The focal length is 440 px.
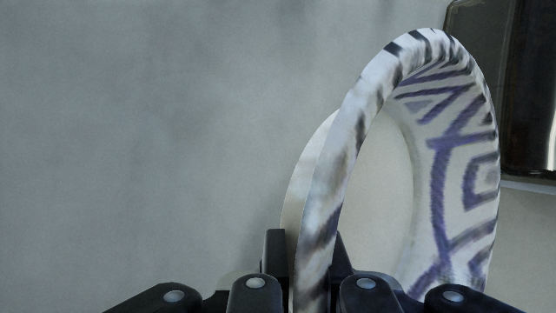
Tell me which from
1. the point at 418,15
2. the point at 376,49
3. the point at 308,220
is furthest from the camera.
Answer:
the point at 418,15

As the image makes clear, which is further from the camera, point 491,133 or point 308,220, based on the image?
point 491,133

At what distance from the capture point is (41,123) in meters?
0.130

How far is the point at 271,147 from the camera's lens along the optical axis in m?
0.205

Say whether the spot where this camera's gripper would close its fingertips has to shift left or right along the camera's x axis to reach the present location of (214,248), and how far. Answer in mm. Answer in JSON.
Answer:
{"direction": "left", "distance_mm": 35}

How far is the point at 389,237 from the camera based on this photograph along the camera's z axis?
21.1 centimetres

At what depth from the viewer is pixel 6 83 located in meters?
0.122

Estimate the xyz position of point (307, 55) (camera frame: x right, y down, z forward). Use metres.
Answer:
(0.014, -0.050, 0.218)

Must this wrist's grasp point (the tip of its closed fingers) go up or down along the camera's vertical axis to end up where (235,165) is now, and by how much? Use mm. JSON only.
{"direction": "up", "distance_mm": 30}

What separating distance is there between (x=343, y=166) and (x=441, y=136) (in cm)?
10.7

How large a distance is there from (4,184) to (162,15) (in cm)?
7.6

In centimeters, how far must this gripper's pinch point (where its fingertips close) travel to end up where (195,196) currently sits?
5.2

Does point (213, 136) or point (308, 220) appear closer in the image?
point (308, 220)

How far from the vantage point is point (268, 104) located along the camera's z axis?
201 millimetres

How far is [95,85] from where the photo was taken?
0.462ft

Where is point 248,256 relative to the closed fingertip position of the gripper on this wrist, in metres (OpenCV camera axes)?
(-0.021, 0.012, 0.052)

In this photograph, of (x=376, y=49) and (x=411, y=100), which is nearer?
(x=411, y=100)

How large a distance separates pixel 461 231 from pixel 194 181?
13.4 centimetres

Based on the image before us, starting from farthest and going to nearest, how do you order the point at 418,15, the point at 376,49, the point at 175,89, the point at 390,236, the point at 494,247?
the point at 494,247 > the point at 418,15 > the point at 376,49 > the point at 390,236 > the point at 175,89

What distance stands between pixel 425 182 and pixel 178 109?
0.128 m

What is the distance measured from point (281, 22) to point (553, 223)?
351mm

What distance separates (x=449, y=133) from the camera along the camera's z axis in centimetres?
20.3

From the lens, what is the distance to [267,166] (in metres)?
0.204

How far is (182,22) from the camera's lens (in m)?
0.163

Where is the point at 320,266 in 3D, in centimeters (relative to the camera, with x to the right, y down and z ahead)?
(1.1, 2.9, 11.4)

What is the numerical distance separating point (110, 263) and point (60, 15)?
8.1 centimetres

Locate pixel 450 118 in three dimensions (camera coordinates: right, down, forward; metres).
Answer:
(0.078, -0.017, 0.197)
